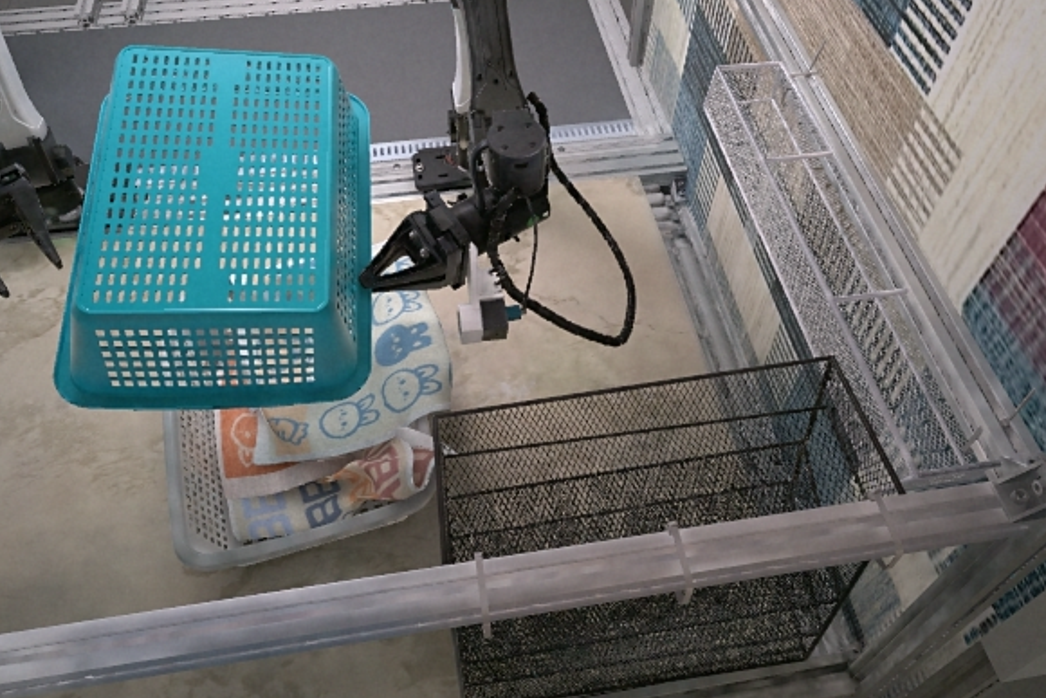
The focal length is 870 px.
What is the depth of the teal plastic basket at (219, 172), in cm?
79.5
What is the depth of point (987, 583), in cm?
64.3
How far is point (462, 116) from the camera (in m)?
1.186
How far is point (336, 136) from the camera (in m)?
0.800
